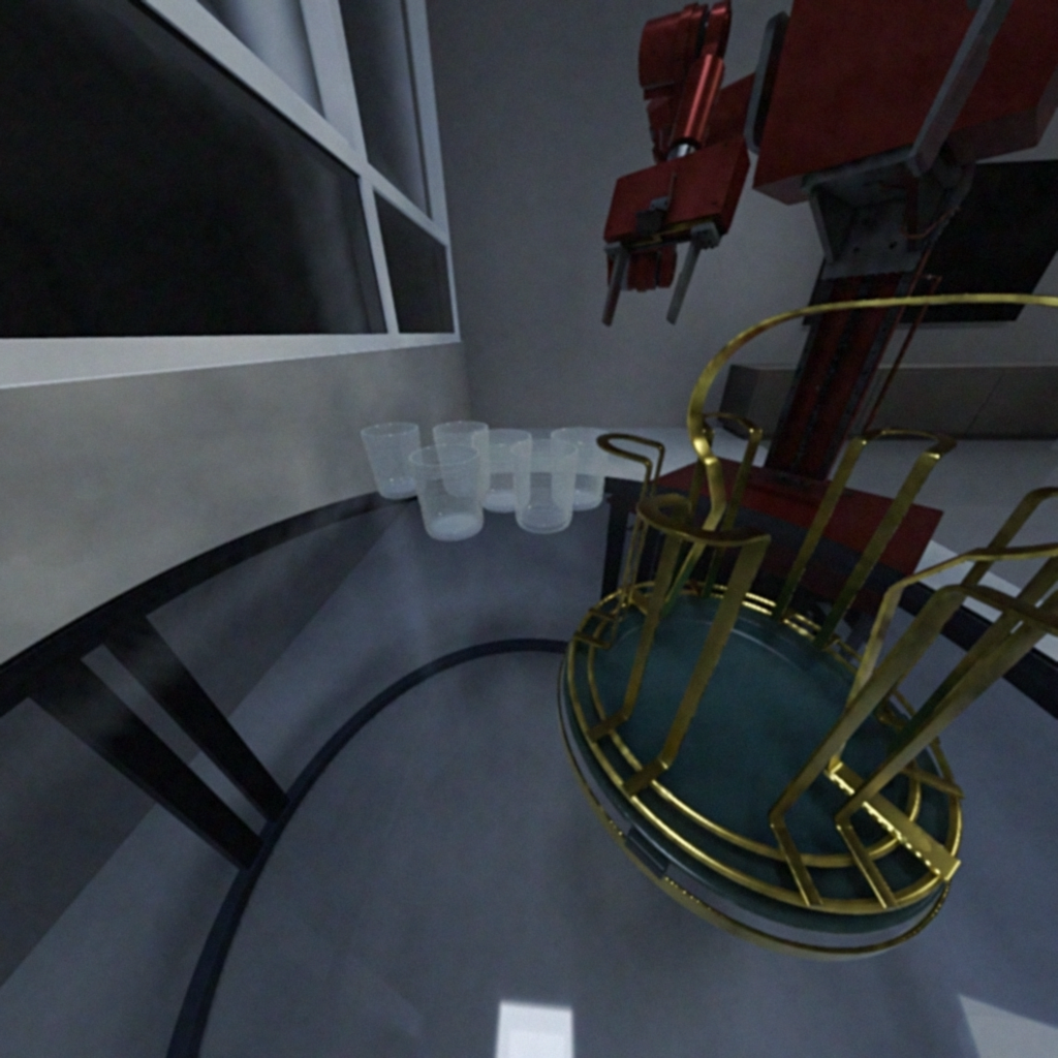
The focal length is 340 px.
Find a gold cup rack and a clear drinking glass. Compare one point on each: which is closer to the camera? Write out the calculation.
Gold cup rack: at (775, 763), depth ≈ 18.2 cm
Clear drinking glass: at (554, 500), depth ≈ 38.9 cm
Depths: 18.2 < 38.9
Closer: gold cup rack
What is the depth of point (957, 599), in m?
0.079
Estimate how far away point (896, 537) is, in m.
0.710
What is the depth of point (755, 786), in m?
0.173
